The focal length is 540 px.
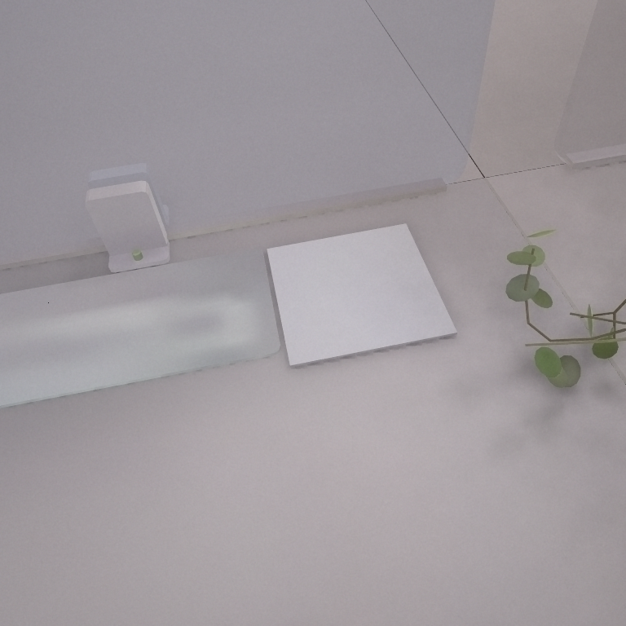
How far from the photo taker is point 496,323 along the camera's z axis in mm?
282

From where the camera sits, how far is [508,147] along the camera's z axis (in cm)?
38.2

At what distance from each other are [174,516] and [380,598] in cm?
9.1

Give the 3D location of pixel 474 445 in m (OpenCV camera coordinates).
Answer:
(0.072, 0.059, 0.239)

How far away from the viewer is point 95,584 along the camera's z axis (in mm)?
213

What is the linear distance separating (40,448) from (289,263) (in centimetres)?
16.1

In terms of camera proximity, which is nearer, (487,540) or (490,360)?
(487,540)

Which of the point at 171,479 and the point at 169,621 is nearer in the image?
the point at 169,621

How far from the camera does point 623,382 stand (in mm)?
254

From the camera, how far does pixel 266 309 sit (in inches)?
11.68

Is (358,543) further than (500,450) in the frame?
No

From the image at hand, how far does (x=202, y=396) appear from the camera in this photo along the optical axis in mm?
265

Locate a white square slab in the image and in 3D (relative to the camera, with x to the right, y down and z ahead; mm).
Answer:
(319, 281), at (4, -18, 307)

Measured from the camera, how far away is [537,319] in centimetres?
28.2

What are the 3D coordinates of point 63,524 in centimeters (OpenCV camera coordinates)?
(-10.7, 9.0, 22.9)

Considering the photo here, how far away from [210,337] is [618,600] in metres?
0.21

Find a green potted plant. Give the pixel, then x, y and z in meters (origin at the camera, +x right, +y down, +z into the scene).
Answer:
[529,288], at (0.095, -0.011, 0.237)

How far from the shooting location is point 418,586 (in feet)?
0.67

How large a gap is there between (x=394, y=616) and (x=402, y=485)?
0.165 ft
